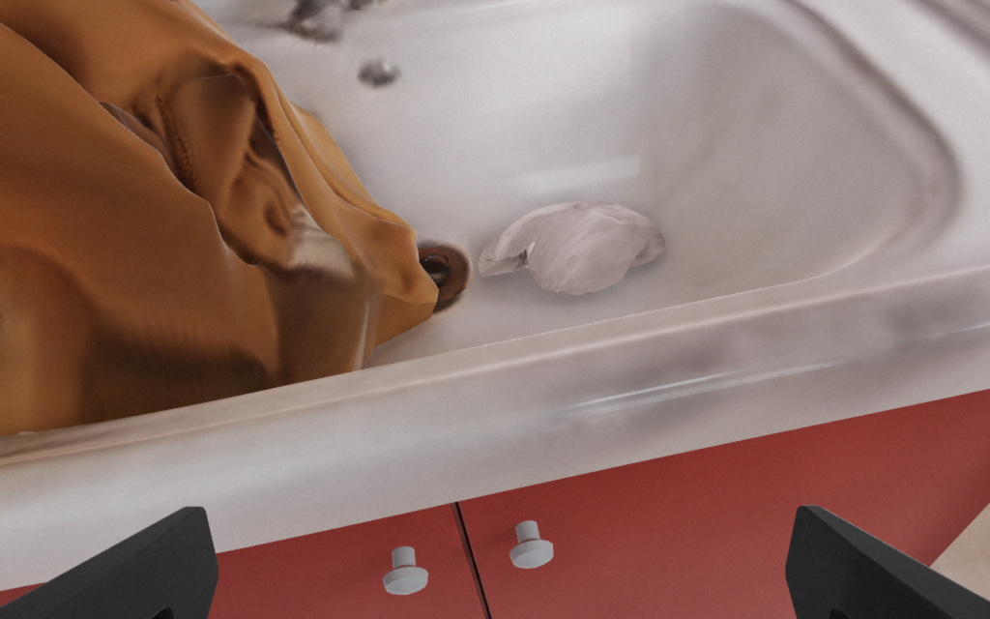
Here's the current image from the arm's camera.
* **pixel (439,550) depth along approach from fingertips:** 8.6 inches.
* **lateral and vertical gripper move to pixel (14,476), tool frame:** 7.2 inches left and 3.6 inches down.
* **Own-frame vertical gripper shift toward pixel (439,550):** Down.
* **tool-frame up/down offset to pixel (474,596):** 10.9 inches down.
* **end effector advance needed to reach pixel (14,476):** 5.1 inches.
